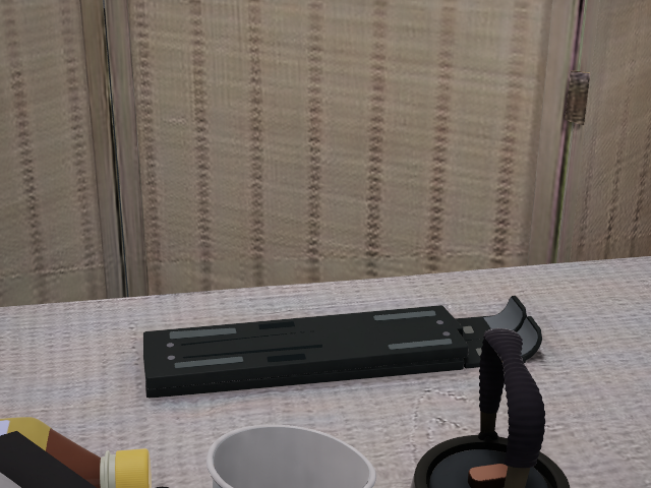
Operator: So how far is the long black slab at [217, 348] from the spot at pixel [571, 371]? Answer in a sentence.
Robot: I get 246 mm.
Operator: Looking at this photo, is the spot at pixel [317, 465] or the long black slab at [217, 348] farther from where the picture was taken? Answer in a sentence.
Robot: My answer is the long black slab at [217, 348].
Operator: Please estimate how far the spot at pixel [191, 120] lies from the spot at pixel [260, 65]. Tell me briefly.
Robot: 107 mm or so.
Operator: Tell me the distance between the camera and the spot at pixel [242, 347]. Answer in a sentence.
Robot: The camera is 715 mm from the spot at pixel [242, 347].
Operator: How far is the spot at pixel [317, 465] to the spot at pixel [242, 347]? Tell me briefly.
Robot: Roughly 227 mm in a straight line.
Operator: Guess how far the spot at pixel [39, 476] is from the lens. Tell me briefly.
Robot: Estimated at 370 mm.
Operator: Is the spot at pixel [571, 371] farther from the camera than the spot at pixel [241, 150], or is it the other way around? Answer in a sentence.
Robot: The spot at pixel [241, 150] is further away.
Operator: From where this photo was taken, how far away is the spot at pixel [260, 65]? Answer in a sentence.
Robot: It's about 1035 mm away.
